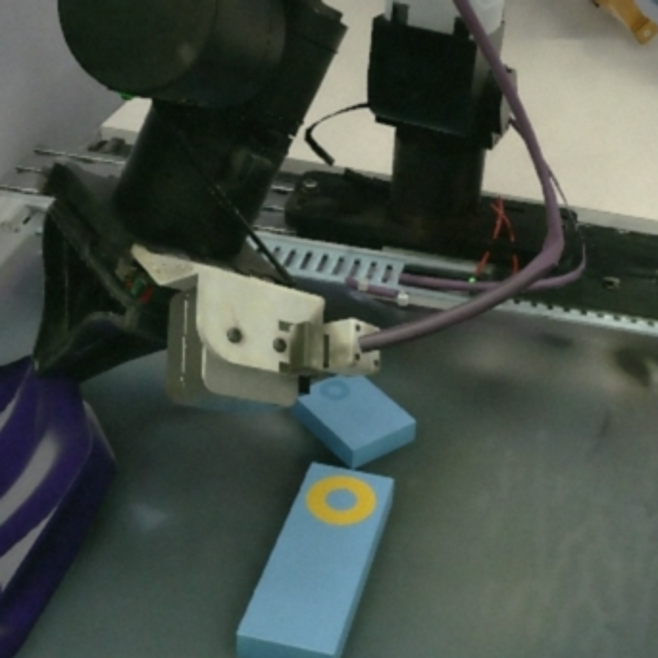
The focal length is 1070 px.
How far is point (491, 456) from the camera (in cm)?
57.1
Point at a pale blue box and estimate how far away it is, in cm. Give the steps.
Position in the image: (322, 583)
Edges: (271, 554), (363, 584)
Size in pixels = sqrt((363 - 271)^2 + (584 - 554)^2) = 97 px
Real size ≈ 4.4 cm
Distance from the camera = focal length * real size / size in pixels = 1070 * 4.4 / 97 = 48.5 cm
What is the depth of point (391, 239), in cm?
72.5
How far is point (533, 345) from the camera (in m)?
0.66
